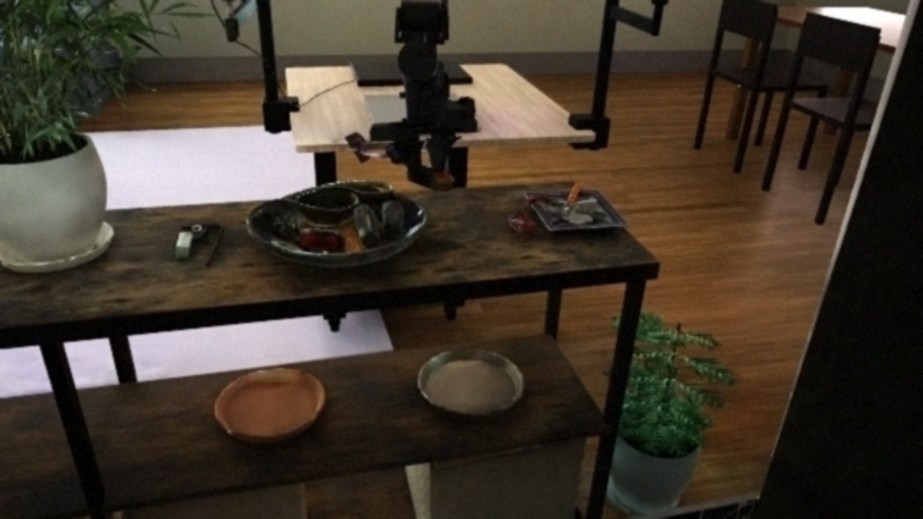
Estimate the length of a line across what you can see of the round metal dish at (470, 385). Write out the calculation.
Actual size ≈ 20.3 cm
Edges: (418, 384), (524, 384)
Size in the image = 524 - 418 = 106 px
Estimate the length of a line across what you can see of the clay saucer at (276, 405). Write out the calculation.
Actual size ≈ 19.2 cm
Edges: (215, 412), (325, 399)
Size in the image = √((325 - 215)² + (412 - 399)²) = 111 px
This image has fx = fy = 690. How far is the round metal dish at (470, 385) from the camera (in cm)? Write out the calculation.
Depth = focal length · actual size / size in the image = 690 · 20.3 / 106 = 132.1 cm
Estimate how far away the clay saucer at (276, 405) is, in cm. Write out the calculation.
Depth = focal length · actual size / size in the image = 690 · 19.2 / 111 = 119.4 cm
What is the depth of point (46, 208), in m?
0.94
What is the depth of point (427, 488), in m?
1.28
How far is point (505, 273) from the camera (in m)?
1.04
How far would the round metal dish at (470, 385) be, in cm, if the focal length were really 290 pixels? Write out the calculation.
Depth = focal length · actual size / size in the image = 290 · 20.3 / 106 = 55.5 cm
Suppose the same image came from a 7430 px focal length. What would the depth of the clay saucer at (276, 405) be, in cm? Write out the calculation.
Depth = focal length · actual size / size in the image = 7430 · 19.2 / 111 = 1285.2 cm
